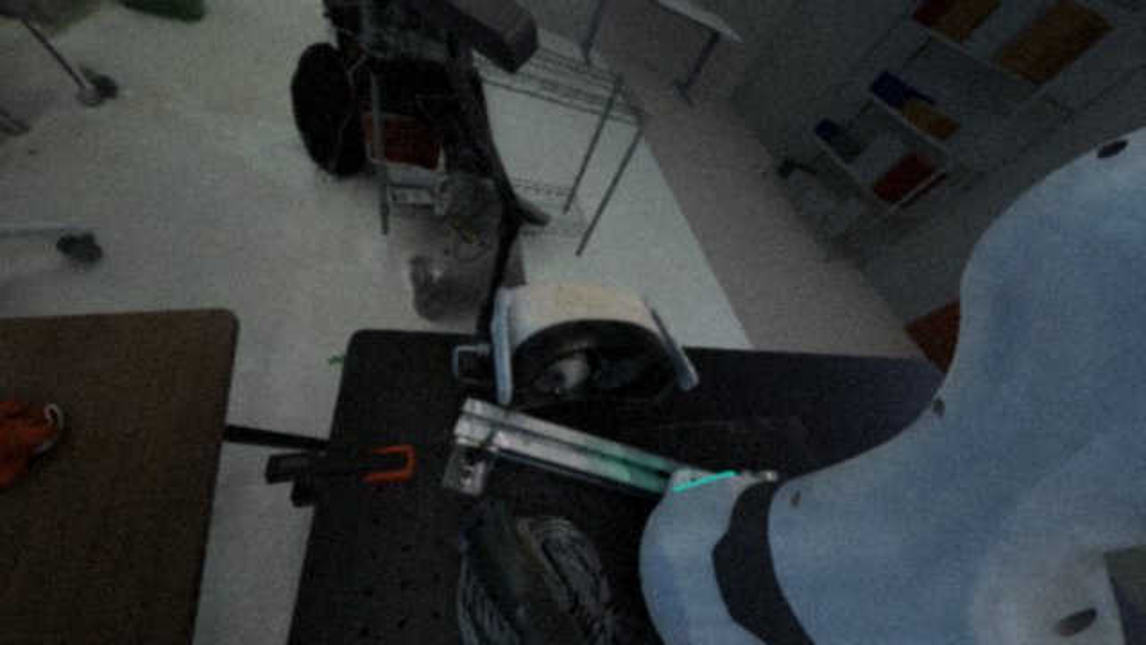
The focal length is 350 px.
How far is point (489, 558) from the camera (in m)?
0.279
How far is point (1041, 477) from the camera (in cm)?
11.9
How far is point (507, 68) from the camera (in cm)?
27.0
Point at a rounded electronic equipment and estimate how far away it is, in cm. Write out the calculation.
Position in the image: (590, 357)
Edges: (587, 283), (598, 399)
Apparent size = sqrt((598 - 587)^2 + (399 - 283)^2) = 117 px
Real size ≈ 12.6 cm
Depth = focal length * real size / apparent size = 350 * 12.6 / 117 = 37.7 cm
